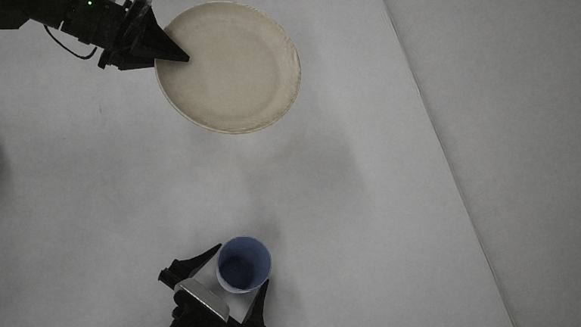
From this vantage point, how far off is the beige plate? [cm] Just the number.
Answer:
75.4
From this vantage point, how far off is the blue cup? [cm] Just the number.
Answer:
86.6
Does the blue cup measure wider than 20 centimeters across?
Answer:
No
